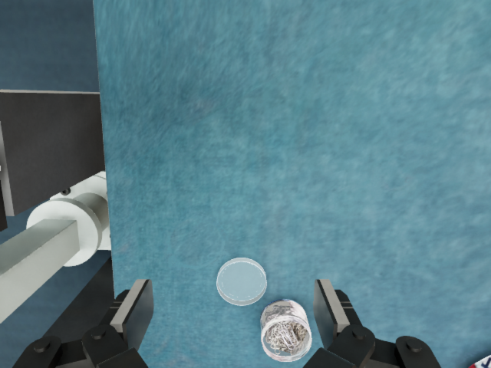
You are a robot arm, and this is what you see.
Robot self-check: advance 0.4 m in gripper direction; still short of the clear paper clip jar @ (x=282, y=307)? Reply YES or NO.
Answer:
NO
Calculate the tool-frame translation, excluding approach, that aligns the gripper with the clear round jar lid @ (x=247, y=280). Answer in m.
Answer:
right: 0.009 m and down: 0.115 m
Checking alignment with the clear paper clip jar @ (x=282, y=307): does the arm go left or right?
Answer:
right
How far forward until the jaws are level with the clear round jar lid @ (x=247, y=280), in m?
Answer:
0.196 m
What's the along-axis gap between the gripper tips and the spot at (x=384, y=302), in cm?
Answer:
19.7 cm
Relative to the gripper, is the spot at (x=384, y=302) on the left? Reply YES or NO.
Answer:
NO
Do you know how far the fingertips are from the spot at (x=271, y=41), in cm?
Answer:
25.3 cm
